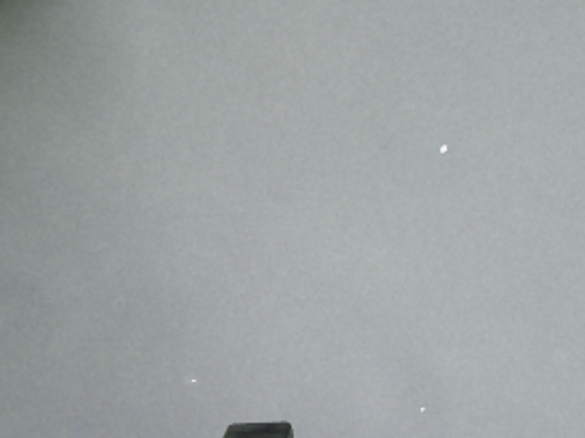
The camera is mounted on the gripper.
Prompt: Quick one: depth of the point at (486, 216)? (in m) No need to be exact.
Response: 0.35 m or so.

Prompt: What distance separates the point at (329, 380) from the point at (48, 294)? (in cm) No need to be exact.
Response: 7 cm or so.

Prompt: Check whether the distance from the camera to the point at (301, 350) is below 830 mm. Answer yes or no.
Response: Yes

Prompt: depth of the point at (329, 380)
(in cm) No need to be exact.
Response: About 35 cm from the camera.

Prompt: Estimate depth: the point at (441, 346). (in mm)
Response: 350 mm or so.

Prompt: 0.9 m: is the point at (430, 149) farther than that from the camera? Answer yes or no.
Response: No

